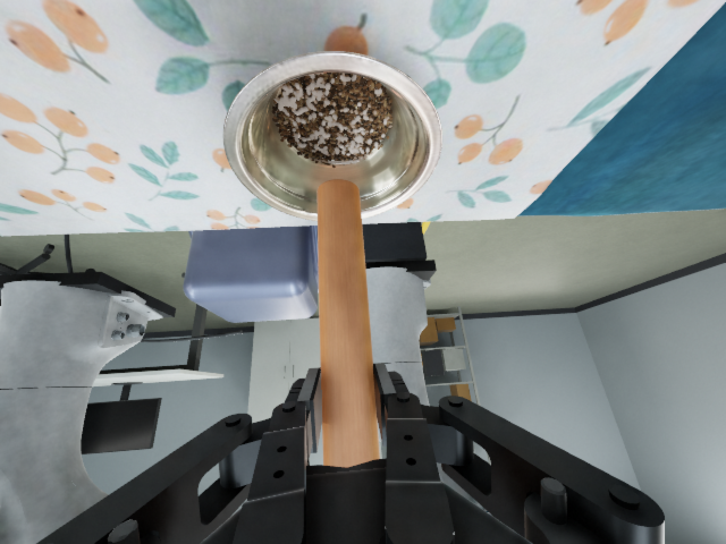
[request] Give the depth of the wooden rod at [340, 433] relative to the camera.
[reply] Measured from the camera, the wooden rod at [340, 433] is 12.7 centimeters away.
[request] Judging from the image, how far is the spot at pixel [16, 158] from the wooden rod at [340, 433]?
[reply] The wooden rod at [340, 433] lies at a distance from the spot at pixel [16, 158] of about 31.2 centimeters.
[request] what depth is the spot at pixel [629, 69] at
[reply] From the lens, the spot at pixel [629, 69] is about 18.5 centimeters away.
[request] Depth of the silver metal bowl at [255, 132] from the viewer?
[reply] The distance between the lens and the silver metal bowl at [255, 132] is 17.6 centimeters.
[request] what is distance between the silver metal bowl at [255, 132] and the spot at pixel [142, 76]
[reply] Straight-line distance, the silver metal bowl at [255, 132] to the spot at pixel [142, 76]: 7.1 centimeters.
